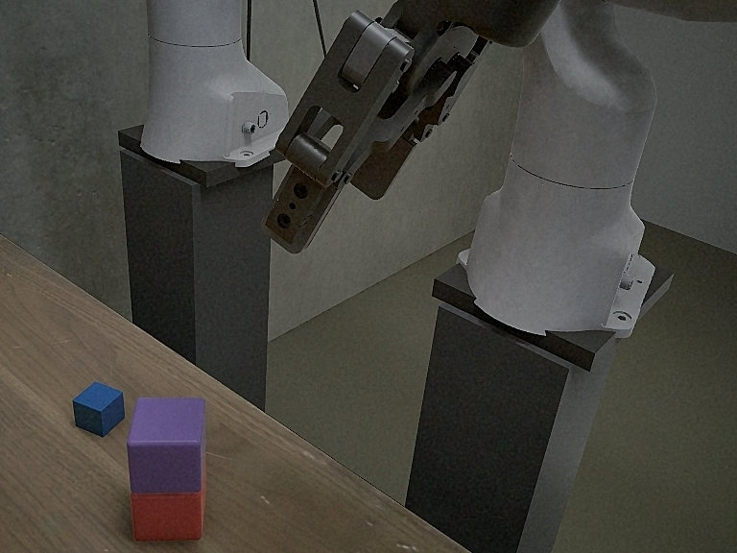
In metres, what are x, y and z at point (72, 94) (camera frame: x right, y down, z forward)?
(-0.532, -0.327, 1.385)

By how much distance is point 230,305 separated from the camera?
1.08 m

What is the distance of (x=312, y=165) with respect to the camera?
28.3 centimetres

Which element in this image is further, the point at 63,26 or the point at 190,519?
the point at 63,26

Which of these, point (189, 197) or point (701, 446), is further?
point (701, 446)

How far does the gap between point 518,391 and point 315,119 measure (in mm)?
483

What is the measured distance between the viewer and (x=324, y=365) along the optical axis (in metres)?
2.07

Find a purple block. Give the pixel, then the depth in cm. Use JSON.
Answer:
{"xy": [174, 429], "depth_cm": 44.8}

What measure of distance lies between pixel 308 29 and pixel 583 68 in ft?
4.21

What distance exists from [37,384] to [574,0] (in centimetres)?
50.9

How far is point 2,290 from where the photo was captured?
2.293 ft

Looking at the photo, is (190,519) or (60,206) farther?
(60,206)

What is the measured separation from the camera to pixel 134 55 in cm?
145.3

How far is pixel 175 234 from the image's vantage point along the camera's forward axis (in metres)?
0.99

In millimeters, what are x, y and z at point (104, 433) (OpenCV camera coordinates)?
(-189, 112, 552)

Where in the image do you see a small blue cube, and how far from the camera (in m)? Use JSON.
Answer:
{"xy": [105, 402], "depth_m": 0.548}

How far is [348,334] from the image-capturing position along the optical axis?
2.20 metres

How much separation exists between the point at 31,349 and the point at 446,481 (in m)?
0.44

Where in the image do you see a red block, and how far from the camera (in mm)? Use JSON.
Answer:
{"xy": [148, 521], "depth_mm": 469}

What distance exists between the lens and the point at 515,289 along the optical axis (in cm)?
69.6
